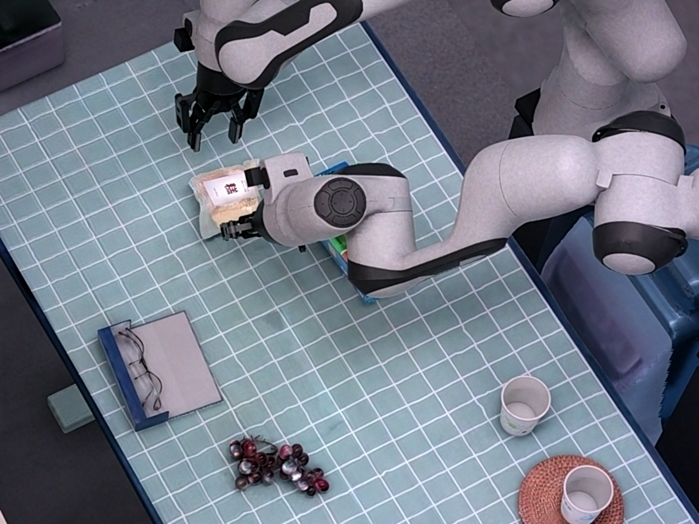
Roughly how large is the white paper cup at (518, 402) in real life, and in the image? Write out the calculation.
True size ~ 6.9 cm
Edges: (502, 388), (539, 419)
Apparent size = sqrt((539 - 502)**2 + (419 - 388)**2) = 48 px
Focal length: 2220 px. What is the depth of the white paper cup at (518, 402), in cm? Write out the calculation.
Distance = focal length * true size / apparent size = 2220 * 6.9 / 48 = 319.1 cm
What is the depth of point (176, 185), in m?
3.404
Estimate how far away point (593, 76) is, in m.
3.276
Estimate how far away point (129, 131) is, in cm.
344.0
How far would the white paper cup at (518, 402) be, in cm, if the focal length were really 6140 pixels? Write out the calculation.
Distance = focal length * true size / apparent size = 6140 * 6.9 / 48 = 882.6 cm
